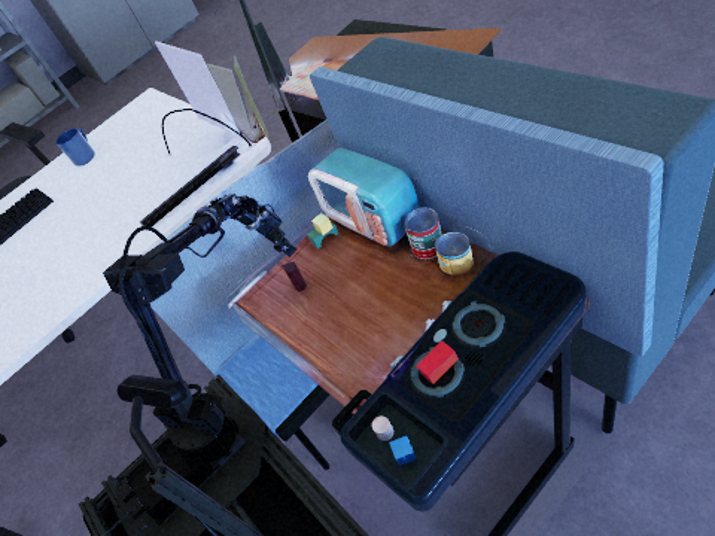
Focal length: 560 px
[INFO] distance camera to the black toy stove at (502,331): 3 ft
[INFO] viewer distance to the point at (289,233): 5 ft
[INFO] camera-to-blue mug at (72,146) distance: 6 ft
